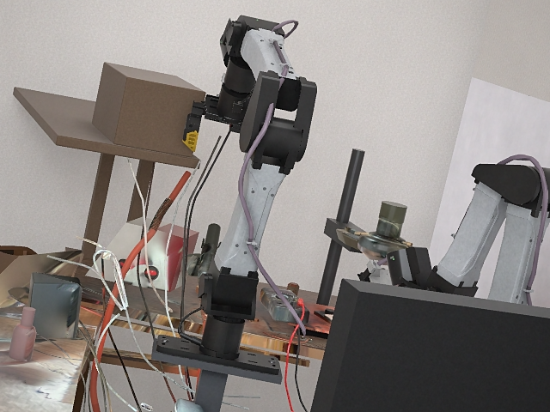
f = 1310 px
The distance from point (100, 268) to the pink bottle at (21, 334) is 0.50 m.
Of the microscope at (379, 243) and the pink bottle at (21, 334), the more remote from the camera is the microscope.
The camera sees point (41, 270) at a depth of 2.14 m.
